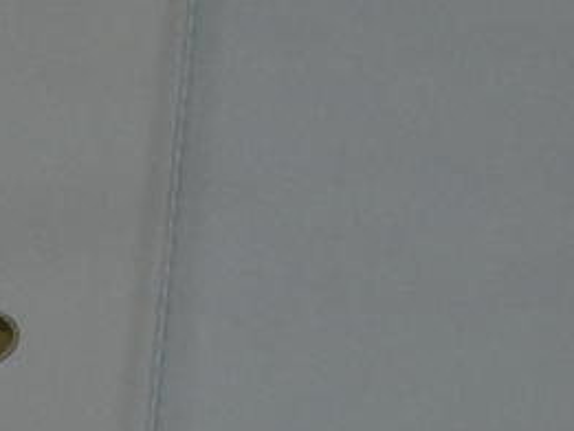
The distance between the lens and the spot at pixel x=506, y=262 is 9.8 inches.
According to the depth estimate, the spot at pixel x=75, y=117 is 10.5 inches from the camera.
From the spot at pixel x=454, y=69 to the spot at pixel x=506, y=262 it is 1.5 inches.
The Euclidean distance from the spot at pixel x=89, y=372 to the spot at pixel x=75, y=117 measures 1.8 inches.
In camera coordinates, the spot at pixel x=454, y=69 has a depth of 10.7 inches.
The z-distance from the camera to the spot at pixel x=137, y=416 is 9.3 inches.
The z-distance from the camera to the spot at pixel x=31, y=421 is 9.2 inches.
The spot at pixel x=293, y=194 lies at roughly 10.1 inches from the camera.
